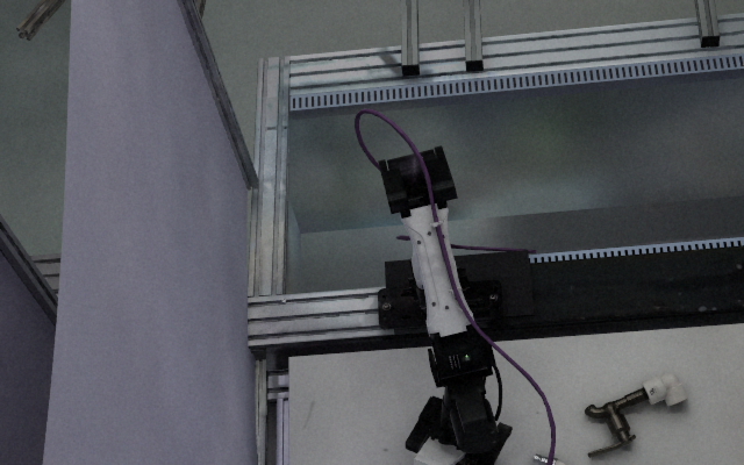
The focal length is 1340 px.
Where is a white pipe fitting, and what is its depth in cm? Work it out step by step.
Position in the image: (674, 394)
Endpoints: (648, 397), (680, 383)
Size in pixels = √((680 − 648)² + (397 − 383)²) = 35 px
Physical size ≈ 5.2 cm
Distance from the camera = focal length × physical size ÷ size in pixels = 1340 × 5.2 ÷ 35 = 199.1 cm
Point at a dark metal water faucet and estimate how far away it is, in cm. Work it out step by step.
Position in the image: (607, 409)
Endpoints: (610, 401), (625, 446)
Size in pixels = √((625 − 610)² + (446 − 401)²) = 47 px
Physical size ≈ 7.1 cm
Distance from the camera = focal length × physical size ÷ size in pixels = 1340 × 7.1 ÷ 47 = 202.4 cm
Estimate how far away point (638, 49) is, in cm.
237.3
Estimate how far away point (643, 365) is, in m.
2.066
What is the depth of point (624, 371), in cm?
206.4
